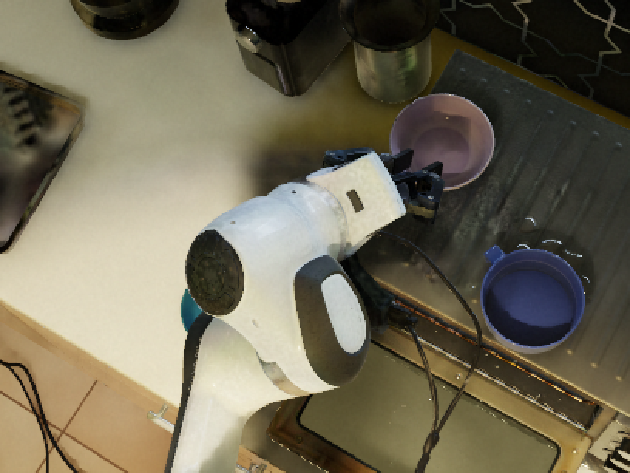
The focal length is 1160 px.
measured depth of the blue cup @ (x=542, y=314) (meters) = 1.23
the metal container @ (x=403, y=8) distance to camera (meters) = 1.57
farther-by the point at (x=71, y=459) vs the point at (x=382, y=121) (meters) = 0.84
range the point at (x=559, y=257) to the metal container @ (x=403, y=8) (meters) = 0.50
